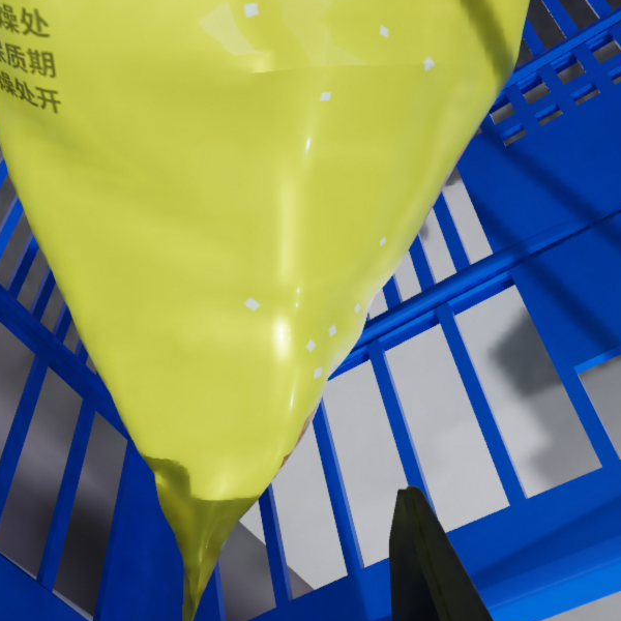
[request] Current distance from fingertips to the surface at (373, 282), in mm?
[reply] I estimate 55 millimeters.
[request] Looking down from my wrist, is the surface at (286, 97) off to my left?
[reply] Nope.
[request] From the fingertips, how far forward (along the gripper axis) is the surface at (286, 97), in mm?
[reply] Close to 29 millimeters.
